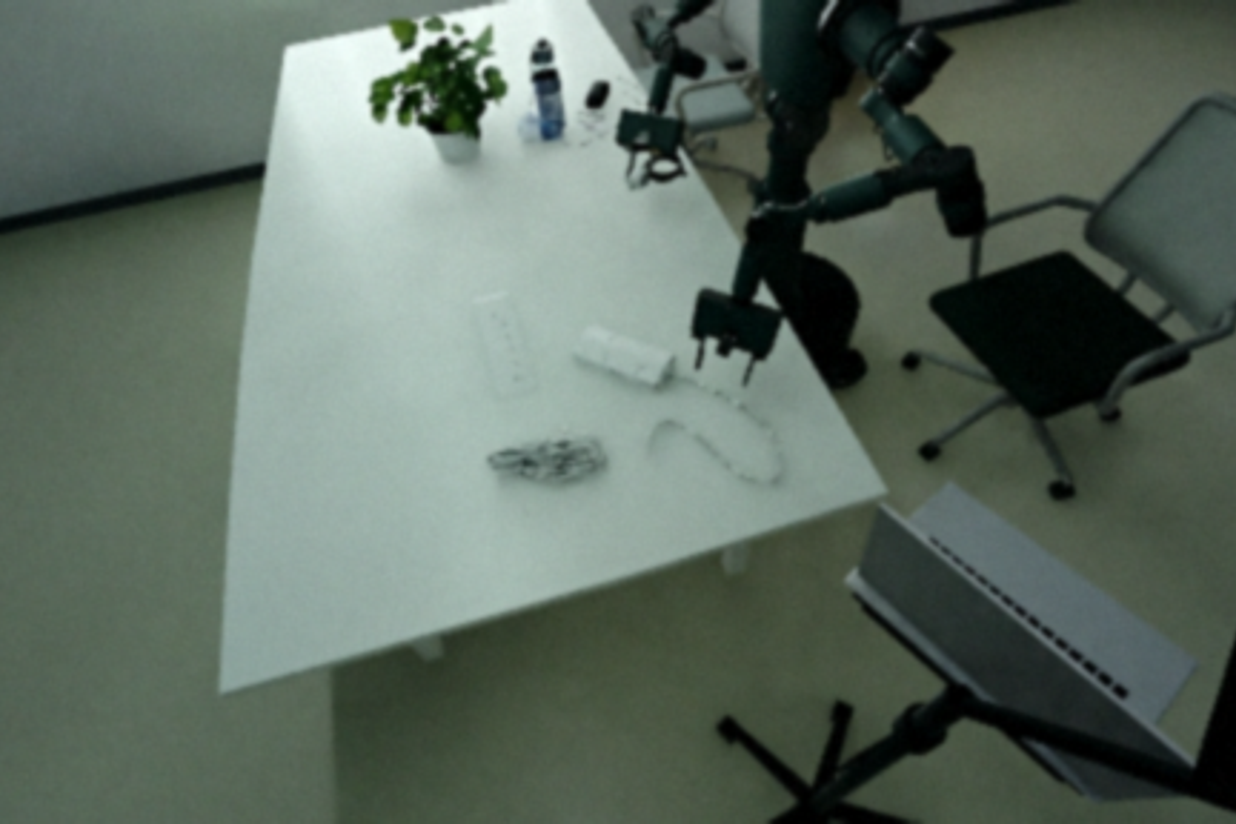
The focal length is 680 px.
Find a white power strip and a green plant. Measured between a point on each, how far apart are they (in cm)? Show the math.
White power strip: pixel (613, 353), depth ≈ 144.4 cm
Green plant: pixel (462, 87), depth ≈ 177.0 cm
Difference in the image plane ≈ 81.8 cm
Depth difference = 177.0 - 144.4 = 32.6 cm
Total distance = √(difference in the image plane² + depth difference²) = √(81.8² + 32.6²) = 88.1 cm
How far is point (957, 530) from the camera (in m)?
0.99
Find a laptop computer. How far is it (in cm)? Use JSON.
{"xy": [994, 582], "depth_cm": 93.8}
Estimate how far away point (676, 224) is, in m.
1.72
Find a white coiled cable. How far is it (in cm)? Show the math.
Position in the image: (562, 442)
Edges: (492, 467), (600, 445)
Apparent size = √((600 - 492)² + (467 - 445)²) = 110 px
Physical size ≈ 20.8 cm
Distance = focal length · physical size / apparent size = 680 · 20.8 / 110 = 128.6 cm
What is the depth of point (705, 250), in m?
1.66
